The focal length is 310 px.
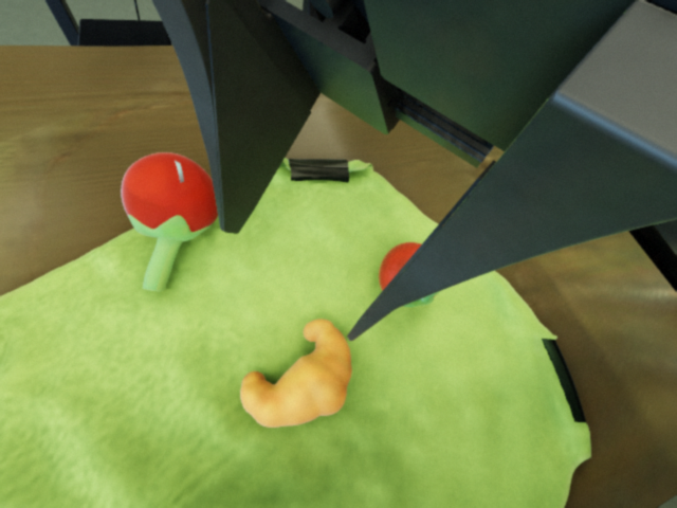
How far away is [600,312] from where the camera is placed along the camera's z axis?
9.16 inches

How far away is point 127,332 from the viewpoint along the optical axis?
0.169 meters

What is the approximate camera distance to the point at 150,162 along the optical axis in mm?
162

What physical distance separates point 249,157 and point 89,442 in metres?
0.151

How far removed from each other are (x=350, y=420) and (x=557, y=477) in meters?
0.121

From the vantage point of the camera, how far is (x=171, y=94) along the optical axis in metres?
0.258

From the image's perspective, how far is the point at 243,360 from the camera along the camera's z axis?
0.172 m

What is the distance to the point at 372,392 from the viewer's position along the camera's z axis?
17.7 cm

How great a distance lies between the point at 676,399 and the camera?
211mm

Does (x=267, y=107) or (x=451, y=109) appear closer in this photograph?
(x=451, y=109)

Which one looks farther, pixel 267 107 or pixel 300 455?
pixel 300 455

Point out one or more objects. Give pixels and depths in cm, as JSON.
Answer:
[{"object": "croissant", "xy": [304, 381], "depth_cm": 14.8}, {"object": "red toy tomato", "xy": [178, 188], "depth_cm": 16.0}]

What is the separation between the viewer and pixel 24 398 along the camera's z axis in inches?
5.82

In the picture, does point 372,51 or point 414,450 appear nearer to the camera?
point 372,51

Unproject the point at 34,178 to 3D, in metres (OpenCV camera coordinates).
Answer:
(-0.201, -0.050, 0.203)

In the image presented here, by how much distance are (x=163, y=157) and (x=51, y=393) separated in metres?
0.130

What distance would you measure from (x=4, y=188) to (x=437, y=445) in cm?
30.7

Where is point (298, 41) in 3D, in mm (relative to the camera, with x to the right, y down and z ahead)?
(-14, -72, 105)
